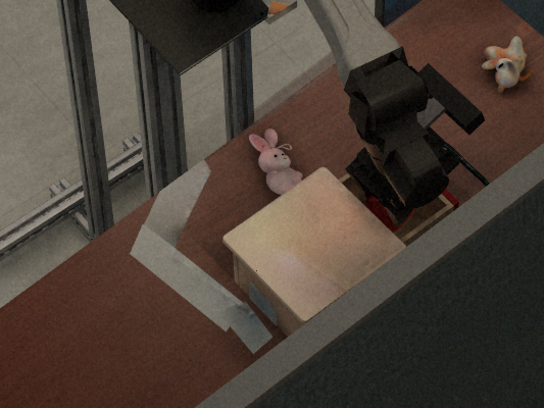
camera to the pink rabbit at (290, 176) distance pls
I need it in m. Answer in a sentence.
Relative to the camera, the pink rabbit at (290, 176) sits at a depth of 3.18 m.
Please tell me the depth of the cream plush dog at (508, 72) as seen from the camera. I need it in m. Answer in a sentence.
The photo places the cream plush dog at (508, 72) at a depth of 3.25 m.
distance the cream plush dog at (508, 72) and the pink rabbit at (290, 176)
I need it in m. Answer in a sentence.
The distance separating the cream plush dog at (508, 72) and the pink rabbit at (290, 176) is roughly 0.31 m.
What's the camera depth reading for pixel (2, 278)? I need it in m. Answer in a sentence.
In camera coordinates, pixel (2, 278) has a depth of 4.01 m.
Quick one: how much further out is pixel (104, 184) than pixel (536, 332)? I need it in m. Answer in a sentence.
The depth gap between pixel (536, 332) and the farther pixel (104, 184) is 0.74 m.
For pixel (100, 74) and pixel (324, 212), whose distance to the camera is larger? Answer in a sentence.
In terms of distance to the camera, between pixel (100, 74) and pixel (324, 212) the larger belongs to pixel (100, 74).
